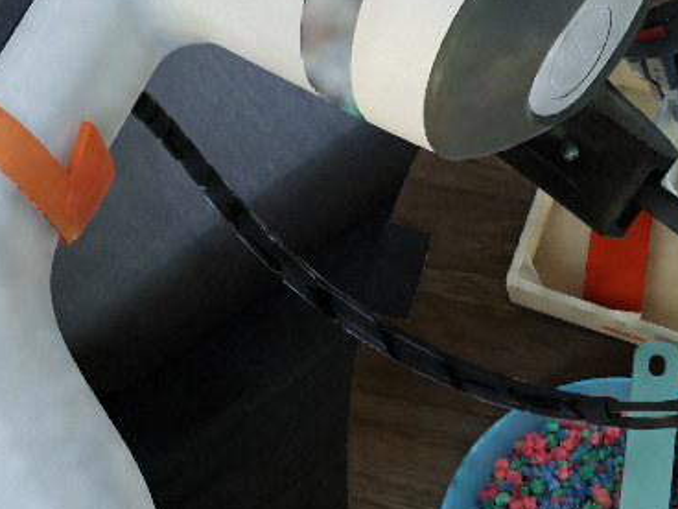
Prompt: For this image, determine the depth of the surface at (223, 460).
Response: 195.9 centimetres

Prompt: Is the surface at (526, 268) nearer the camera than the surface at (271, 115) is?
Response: yes

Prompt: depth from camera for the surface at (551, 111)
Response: 52.1 centimetres

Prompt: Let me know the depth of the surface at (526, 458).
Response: 83.4 centimetres

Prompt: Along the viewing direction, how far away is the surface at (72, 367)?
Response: 49.2 centimetres

